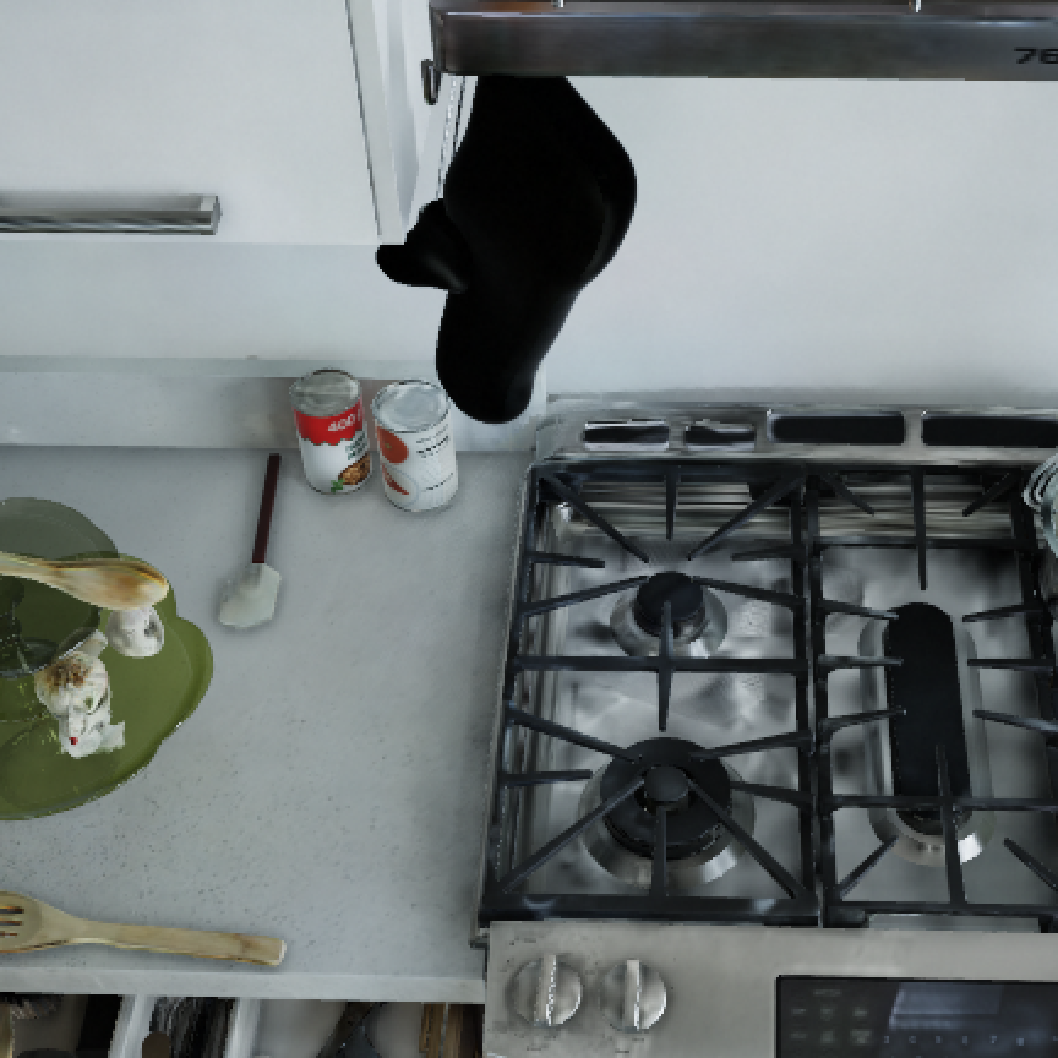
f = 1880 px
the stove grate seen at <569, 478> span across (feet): 0.9
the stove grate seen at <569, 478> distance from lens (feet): 6.2
